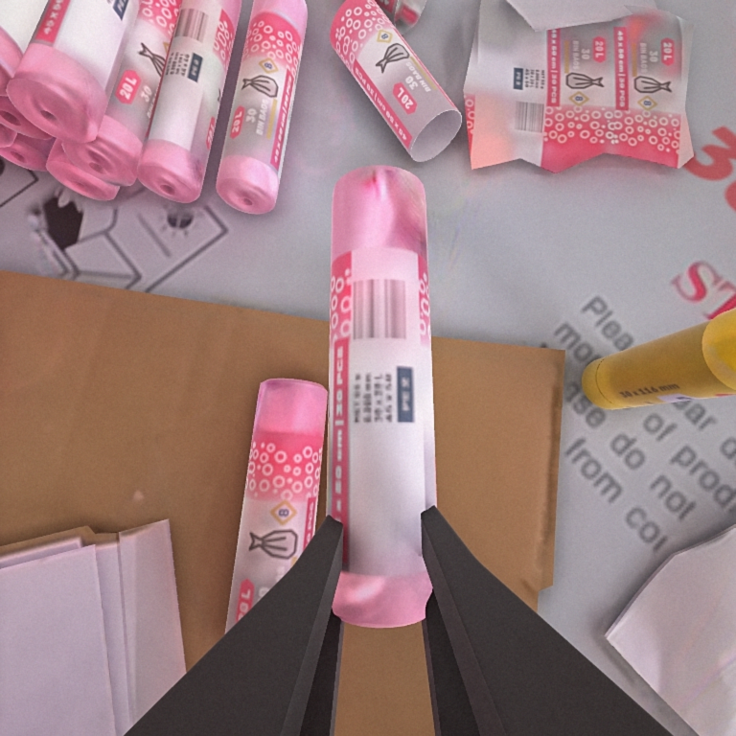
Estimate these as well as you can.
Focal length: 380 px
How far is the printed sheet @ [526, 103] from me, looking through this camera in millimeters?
195

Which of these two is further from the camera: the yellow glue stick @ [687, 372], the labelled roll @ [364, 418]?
yellow glue stick

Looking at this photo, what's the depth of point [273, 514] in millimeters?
143

